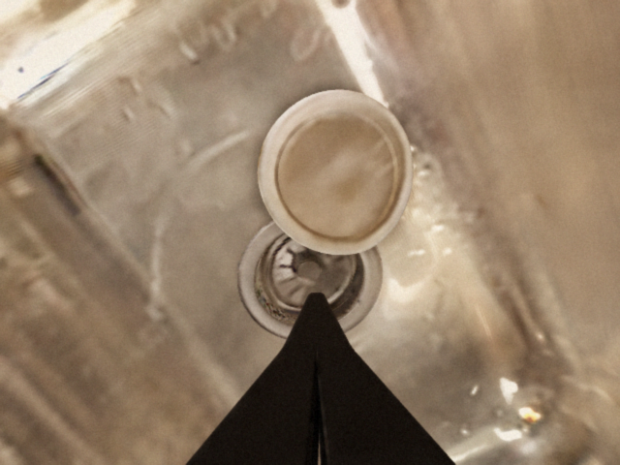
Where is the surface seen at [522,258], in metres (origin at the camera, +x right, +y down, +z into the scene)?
(0.134, 0.016, 0.216)

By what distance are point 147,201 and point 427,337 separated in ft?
0.693

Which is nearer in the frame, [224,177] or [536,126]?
[536,126]

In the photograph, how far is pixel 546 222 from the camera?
0.608 ft

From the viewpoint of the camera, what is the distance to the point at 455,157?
8.16 inches

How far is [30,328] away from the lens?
18.6cm

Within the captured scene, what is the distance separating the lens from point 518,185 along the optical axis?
189 millimetres

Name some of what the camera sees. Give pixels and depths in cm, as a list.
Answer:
- round sink strainer lid (338, 187): 21.1 cm

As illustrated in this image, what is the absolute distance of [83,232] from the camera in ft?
0.683

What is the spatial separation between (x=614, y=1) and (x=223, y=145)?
177 mm

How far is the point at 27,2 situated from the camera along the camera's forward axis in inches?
6.36

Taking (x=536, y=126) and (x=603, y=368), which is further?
(x=603, y=368)

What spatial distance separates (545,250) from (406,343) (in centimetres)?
10.9

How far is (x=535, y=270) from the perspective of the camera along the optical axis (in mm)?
215

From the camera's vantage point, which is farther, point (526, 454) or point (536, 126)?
point (526, 454)

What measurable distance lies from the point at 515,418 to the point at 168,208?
0.295m

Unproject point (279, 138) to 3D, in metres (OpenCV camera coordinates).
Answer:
(-0.018, -0.055, 0.200)

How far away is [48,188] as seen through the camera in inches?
7.89
